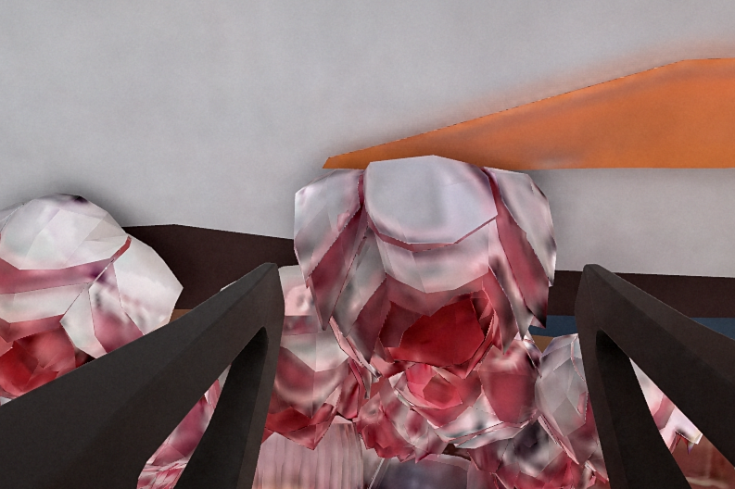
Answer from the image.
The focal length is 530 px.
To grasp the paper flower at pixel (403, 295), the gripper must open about 52mm.
